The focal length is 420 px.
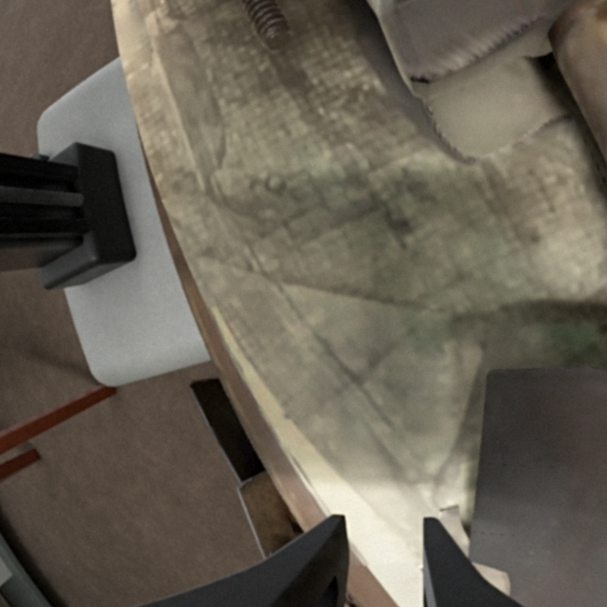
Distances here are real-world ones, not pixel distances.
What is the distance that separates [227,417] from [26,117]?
2.787ft

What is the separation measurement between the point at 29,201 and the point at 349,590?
445mm

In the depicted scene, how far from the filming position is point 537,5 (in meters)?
0.051

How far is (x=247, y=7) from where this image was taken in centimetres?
7.3

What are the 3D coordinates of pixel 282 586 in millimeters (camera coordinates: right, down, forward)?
(-5, 38, 49)

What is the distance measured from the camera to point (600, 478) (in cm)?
6.9

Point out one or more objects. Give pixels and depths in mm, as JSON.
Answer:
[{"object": "reddish-brown armchair", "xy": [34, 425], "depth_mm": 635}, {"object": "dark grey sheet", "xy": [553, 479], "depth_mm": 76}]

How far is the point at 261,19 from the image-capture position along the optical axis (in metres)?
0.072

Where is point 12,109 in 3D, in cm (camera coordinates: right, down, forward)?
(-80.2, -44.1, 84.8)

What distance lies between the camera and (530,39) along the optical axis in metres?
0.060

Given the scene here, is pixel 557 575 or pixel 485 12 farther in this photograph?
pixel 557 575

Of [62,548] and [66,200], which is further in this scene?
[62,548]

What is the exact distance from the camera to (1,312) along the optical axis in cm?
94.3

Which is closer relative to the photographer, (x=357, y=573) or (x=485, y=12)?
(x=485, y=12)

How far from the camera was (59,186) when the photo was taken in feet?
1.434

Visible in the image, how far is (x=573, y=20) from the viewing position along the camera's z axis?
5.1 centimetres

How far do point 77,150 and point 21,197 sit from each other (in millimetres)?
124

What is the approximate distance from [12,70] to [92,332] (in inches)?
32.92
